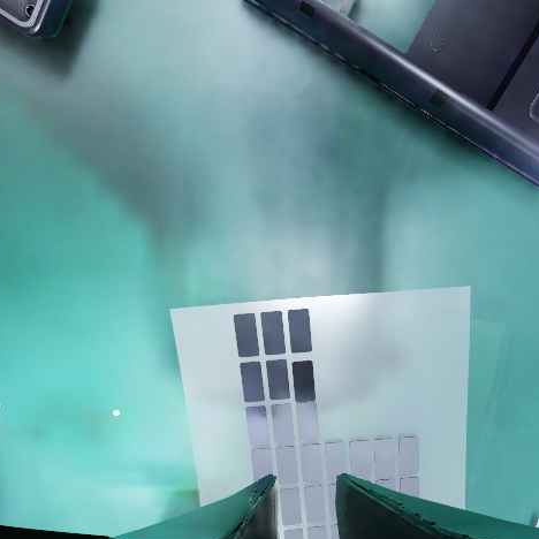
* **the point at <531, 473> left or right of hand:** Right
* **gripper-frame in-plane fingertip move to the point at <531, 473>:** Right 104 millimeters, then down 42 millimeters
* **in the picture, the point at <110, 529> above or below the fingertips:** Below
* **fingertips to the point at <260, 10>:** Left 14 millimeters, then up 136 millimeters, then forward 36 millimeters
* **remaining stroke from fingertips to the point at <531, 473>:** 38 millimeters
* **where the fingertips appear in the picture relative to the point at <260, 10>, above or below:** Below
